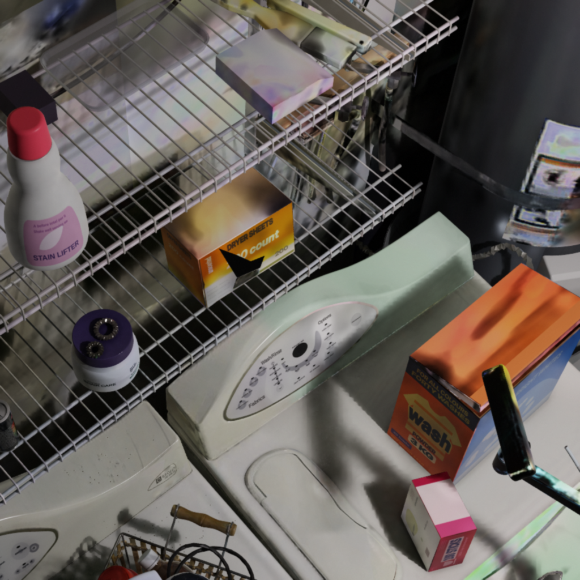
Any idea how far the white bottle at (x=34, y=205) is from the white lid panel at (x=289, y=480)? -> ~0.86 m.
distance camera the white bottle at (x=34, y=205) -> ~1.28 m.
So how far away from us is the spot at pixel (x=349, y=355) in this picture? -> ~2.10 m.
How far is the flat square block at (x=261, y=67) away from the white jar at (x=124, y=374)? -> ~0.50 m.
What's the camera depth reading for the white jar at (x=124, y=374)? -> ~1.68 m.
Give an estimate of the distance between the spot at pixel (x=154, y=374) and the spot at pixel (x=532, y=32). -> ~1.12 m.
